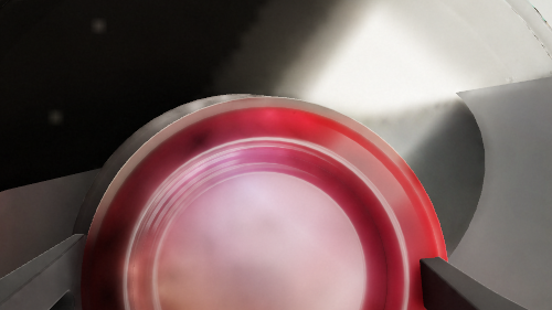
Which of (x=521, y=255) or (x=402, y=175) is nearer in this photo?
(x=402, y=175)

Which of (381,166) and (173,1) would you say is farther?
(173,1)

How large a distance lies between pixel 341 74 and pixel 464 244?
0.220ft

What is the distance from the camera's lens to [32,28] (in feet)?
0.496

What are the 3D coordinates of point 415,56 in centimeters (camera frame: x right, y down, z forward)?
(4.6, -3.3, 15.4)

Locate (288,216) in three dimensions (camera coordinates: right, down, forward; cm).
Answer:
(0.3, 1.5, 10.4)

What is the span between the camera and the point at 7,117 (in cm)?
14.5

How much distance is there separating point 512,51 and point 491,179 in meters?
0.046

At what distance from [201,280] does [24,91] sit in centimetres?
9.8

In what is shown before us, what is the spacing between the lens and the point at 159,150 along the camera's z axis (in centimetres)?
10.2

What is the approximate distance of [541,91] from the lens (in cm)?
15.7

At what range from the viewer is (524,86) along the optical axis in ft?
0.515

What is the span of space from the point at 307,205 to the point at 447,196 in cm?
6.3

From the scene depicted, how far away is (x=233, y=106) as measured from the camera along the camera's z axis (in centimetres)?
10.8

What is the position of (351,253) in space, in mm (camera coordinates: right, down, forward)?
(17, 23, 103)

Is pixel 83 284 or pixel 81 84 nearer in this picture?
pixel 83 284

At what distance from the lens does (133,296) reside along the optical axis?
9.5 centimetres

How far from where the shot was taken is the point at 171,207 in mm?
103

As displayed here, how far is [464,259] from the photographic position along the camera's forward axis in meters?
0.144

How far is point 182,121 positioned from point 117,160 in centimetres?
2.6
